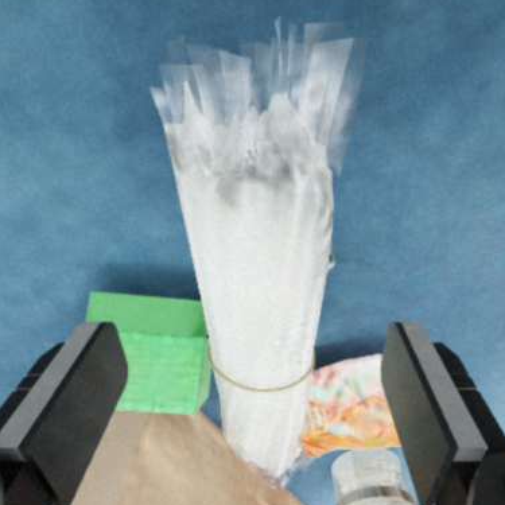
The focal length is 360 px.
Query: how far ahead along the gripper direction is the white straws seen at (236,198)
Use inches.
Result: 1.1
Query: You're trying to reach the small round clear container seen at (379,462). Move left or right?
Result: right
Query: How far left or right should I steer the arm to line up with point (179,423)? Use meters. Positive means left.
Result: 0.058
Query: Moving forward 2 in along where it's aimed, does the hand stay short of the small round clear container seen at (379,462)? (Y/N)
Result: Y
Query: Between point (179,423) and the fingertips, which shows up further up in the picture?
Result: the fingertips
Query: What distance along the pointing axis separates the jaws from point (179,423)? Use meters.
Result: 0.075
